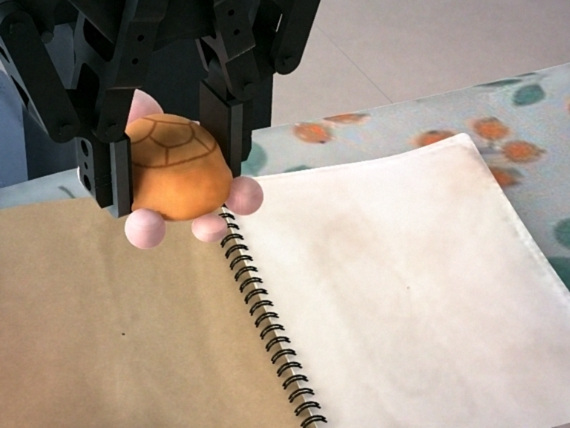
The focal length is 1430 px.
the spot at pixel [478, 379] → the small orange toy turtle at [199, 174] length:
18.6 cm
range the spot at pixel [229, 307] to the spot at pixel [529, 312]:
14.3 cm
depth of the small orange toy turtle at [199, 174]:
54.1 cm
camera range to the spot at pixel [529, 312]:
68.5 cm
